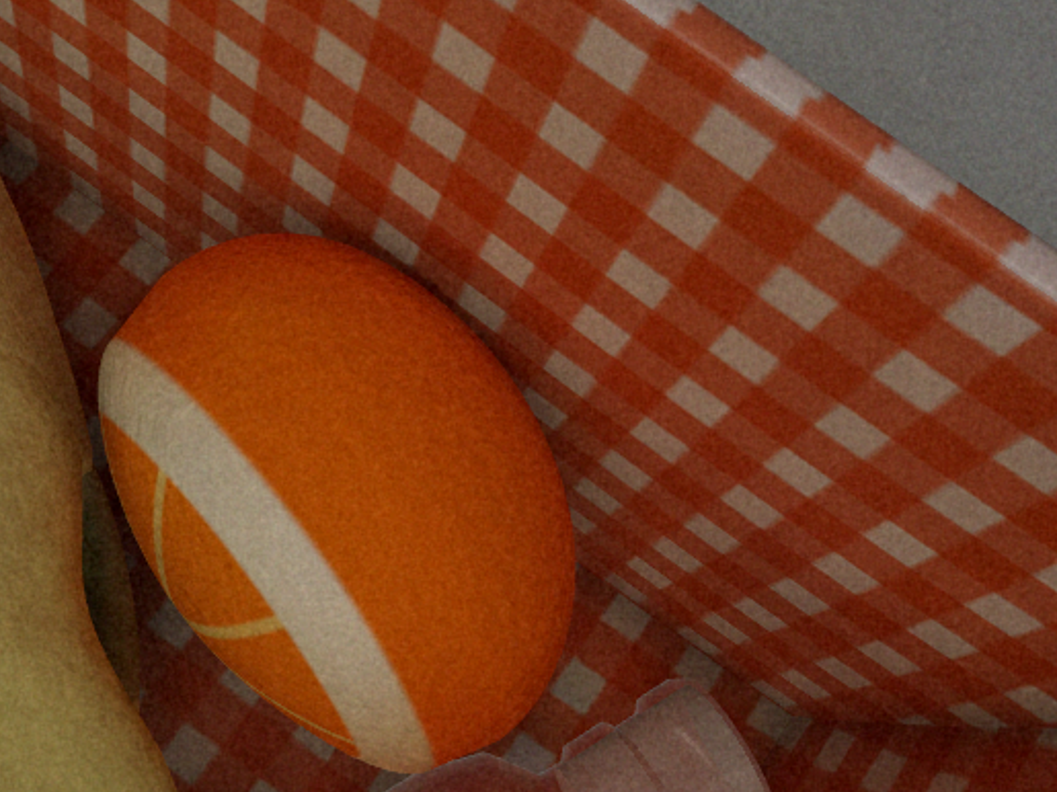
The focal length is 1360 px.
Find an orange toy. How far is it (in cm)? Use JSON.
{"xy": [271, 378], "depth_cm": 11.3}
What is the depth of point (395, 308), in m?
0.120
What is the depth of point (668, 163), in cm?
10.1
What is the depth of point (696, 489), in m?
0.134
